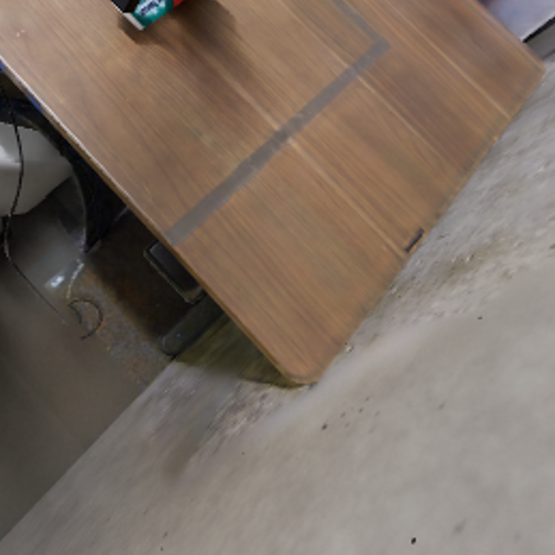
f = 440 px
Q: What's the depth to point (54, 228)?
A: 121.8 centimetres
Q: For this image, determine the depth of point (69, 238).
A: 123.3 centimetres
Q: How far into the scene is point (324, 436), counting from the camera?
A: 44.0 centimetres
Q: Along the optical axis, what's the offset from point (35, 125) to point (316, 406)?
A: -70.9 centimetres
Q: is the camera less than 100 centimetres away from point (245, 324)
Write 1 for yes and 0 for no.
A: 1
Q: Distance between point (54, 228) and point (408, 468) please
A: 119.8 centimetres
